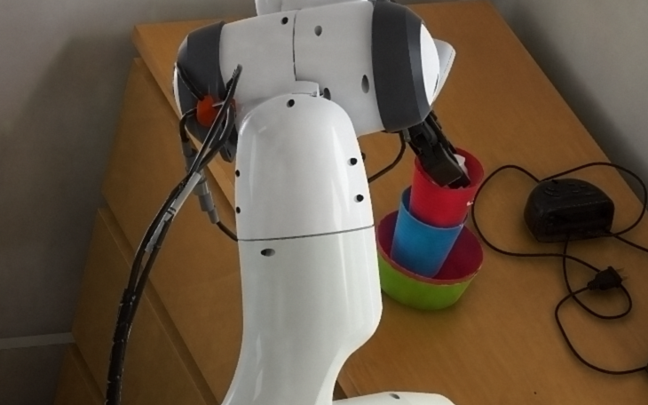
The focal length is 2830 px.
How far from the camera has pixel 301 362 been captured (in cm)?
221.4

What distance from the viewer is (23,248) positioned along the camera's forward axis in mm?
3614

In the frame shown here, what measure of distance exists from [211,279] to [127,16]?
392mm

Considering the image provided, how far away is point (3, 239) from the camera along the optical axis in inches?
141.33

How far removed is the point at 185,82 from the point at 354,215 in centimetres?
18.6

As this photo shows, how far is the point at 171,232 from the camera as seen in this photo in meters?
3.292

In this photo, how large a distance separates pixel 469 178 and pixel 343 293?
30.16 inches

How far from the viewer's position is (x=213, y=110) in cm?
228.3

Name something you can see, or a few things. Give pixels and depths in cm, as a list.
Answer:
- black cable (604, 280): 311.5 cm
- green bowl (447, 297): 301.9 cm

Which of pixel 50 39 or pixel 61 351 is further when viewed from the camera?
pixel 61 351

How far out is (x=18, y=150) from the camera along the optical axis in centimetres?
349.6

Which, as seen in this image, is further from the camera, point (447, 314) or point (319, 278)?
point (447, 314)

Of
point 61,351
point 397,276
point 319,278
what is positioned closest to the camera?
point 319,278

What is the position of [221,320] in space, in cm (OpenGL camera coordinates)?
(-11.6, -13.3, -319.3)

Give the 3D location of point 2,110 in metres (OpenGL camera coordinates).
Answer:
(-0.391, 0.112, -3.441)

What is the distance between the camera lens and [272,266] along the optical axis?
2.223 metres

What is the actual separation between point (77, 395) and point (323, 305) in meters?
1.405

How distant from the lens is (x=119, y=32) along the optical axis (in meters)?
3.430
